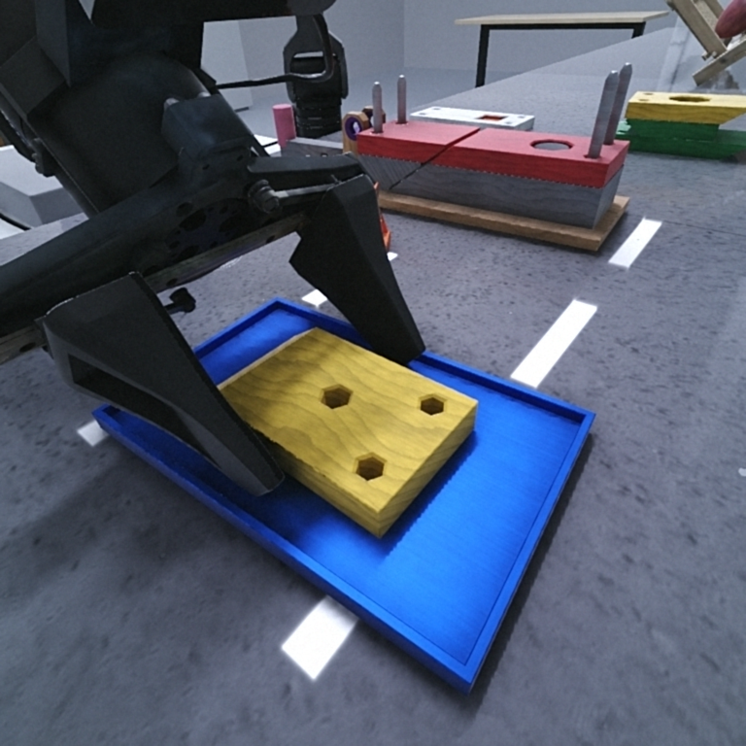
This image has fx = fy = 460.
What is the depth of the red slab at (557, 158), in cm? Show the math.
Real size ≈ 10.9 cm
Endpoints: (448, 148), (621, 165)
Size in pixels = √((621 − 448)² + (165 − 148)²) = 174 px
Depth = focal length × real size ÷ size in pixels = 460 × 10.9 ÷ 174 = 28.8 cm
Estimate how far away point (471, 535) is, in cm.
13.5
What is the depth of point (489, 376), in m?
0.182
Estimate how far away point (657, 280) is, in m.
0.254
